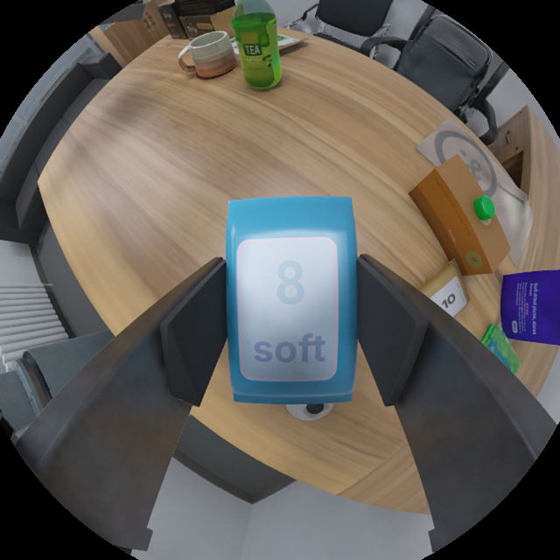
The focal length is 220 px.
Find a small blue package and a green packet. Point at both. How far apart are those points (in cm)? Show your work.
Small blue package: pixel (299, 354), depth ≈ 7.8 cm
Green packet: pixel (505, 347), depth ≈ 21.1 cm
Offset in the image plane ≈ 38.9 cm
Depth offset = 21.1 - 7.8 = 13.3 cm
Straight-line distance = √(offset in the image plane² + depth offset²) = √(38.9² + 13.3²) = 41.1 cm
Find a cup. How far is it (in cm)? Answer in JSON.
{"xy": [207, 46], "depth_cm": 19.8}
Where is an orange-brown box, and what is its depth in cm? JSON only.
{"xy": [479, 256], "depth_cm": 18.6}
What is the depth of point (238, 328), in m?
0.08
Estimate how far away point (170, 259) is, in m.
0.27
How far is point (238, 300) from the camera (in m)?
0.08
